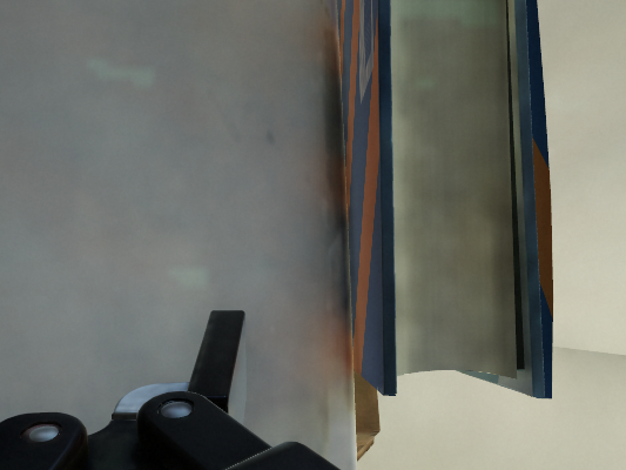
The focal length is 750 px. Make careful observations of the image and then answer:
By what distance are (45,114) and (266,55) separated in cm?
7.8

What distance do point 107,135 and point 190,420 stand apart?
0.134 metres

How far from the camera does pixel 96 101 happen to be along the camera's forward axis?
0.744 ft

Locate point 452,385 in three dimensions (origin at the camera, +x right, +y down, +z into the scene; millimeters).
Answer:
(179, 194, 957)

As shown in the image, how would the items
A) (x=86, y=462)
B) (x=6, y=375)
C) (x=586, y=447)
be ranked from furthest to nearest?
(x=586, y=447) → (x=6, y=375) → (x=86, y=462)

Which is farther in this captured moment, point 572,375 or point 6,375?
point 572,375

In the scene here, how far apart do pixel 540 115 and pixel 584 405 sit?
936 millimetres

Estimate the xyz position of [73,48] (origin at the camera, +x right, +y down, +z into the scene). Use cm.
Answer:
(-7.5, -5.9, 23.5)

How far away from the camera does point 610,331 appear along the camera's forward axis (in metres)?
0.997

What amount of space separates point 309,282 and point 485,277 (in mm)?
72

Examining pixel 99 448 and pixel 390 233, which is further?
pixel 390 233

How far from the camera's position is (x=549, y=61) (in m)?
0.571

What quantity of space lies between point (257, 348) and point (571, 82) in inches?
18.59

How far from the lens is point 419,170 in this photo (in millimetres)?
153

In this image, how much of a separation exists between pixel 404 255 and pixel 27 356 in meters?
0.096

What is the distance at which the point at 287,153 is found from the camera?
0.778 feet

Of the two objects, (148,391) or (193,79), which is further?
(193,79)

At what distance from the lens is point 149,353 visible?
19.0 centimetres

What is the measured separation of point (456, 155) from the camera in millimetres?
154

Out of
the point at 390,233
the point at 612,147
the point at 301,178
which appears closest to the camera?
the point at 390,233

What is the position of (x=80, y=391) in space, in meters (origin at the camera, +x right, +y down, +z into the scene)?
(-0.056, 0.038, 0.180)

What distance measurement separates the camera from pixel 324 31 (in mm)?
272

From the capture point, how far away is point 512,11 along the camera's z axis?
6.13 inches
